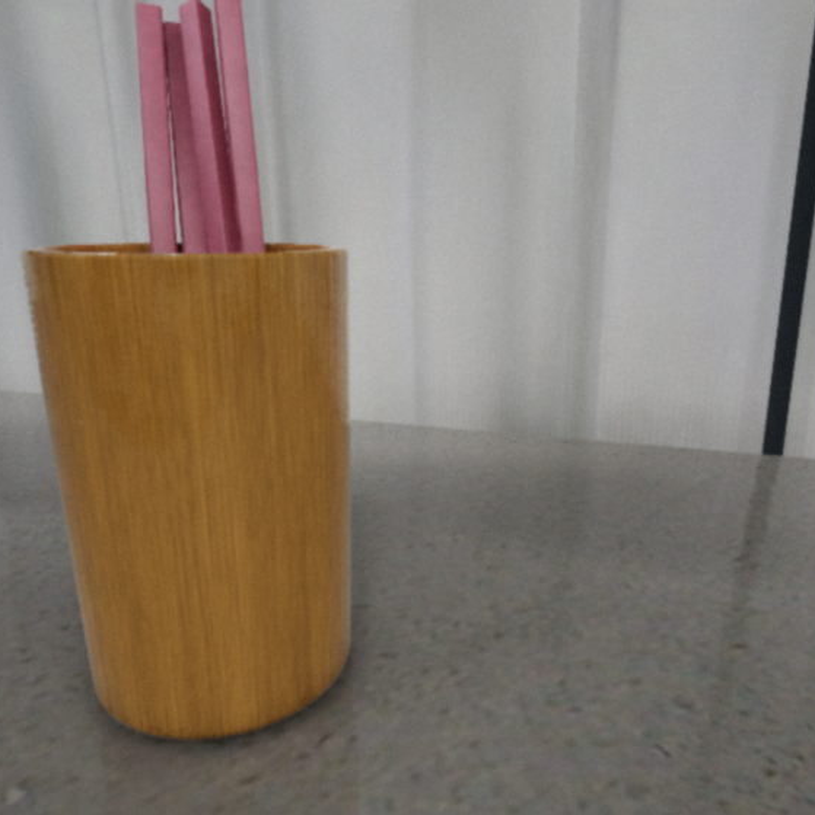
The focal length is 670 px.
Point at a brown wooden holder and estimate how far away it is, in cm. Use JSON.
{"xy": [174, 352], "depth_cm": 14.8}
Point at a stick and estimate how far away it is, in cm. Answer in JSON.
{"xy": [158, 149], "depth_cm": 20.5}
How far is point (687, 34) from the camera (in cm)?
39.3
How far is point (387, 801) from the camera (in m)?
0.163
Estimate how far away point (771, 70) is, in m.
0.385
